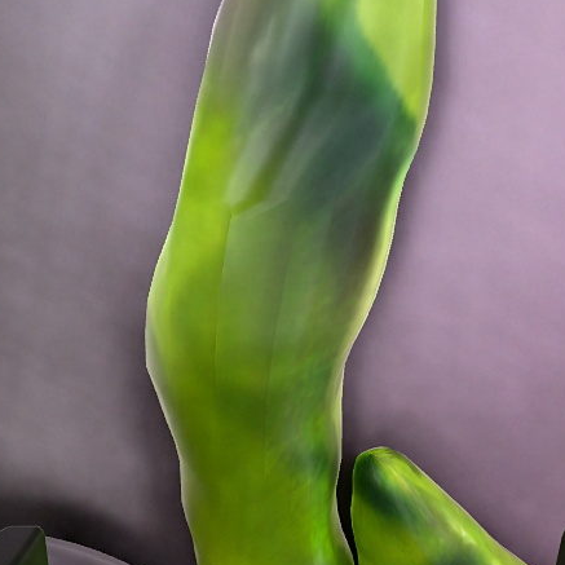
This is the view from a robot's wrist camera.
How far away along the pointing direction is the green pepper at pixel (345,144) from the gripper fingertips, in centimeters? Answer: 2.7
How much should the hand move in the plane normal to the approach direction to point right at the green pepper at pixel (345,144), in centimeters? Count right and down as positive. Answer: [0.6, -4.1]
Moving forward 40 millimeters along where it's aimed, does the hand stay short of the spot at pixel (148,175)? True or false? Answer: true
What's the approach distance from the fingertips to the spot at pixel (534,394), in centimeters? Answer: 5.5
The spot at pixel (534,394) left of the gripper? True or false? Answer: false
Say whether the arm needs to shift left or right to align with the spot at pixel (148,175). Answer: left
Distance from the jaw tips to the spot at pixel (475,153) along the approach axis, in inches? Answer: 2.0
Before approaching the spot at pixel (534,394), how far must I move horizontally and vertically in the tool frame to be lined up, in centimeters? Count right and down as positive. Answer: [4.9, 1.2]
